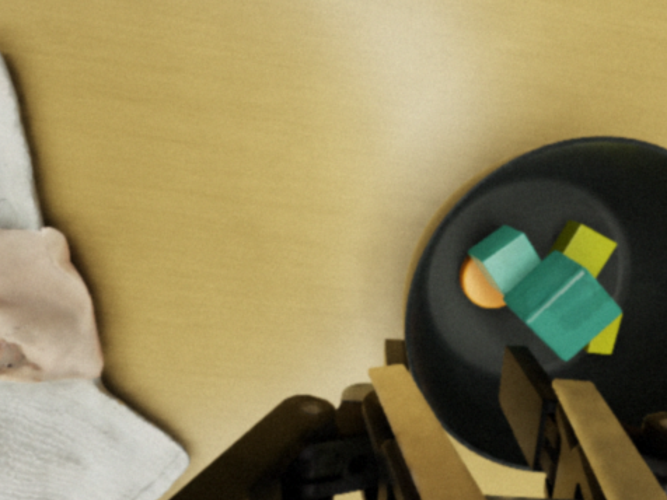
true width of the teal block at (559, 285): 4.4 cm
